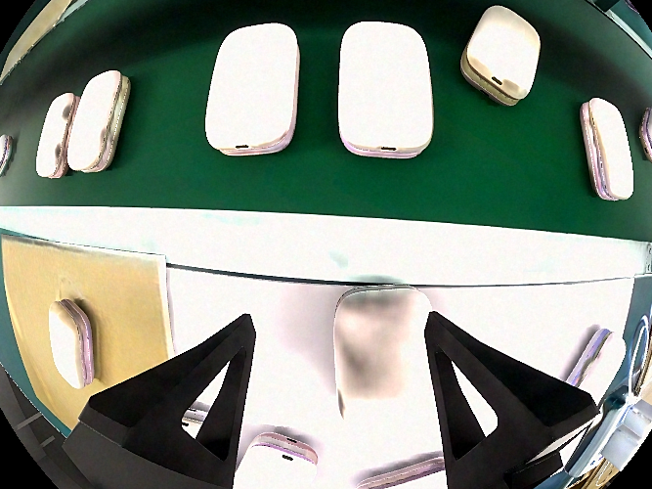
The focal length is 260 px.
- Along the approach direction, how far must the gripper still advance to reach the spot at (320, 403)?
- 15mm
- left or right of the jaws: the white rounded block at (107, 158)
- left
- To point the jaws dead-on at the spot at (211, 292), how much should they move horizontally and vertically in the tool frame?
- 90mm to the left, 29mm down
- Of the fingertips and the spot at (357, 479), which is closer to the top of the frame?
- the fingertips
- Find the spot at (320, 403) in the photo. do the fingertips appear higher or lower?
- higher
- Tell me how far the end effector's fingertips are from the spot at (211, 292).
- 108mm
